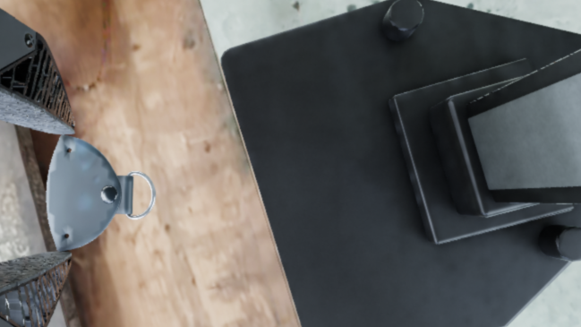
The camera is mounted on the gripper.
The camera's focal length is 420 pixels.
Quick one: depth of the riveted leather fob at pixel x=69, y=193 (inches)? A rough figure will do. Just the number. 7
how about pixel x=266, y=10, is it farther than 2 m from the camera no
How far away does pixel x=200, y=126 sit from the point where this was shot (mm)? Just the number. 233
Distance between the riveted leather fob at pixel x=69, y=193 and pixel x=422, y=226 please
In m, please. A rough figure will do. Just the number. 0.64
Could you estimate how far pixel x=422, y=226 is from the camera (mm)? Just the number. 730
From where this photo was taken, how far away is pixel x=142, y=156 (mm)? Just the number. 230
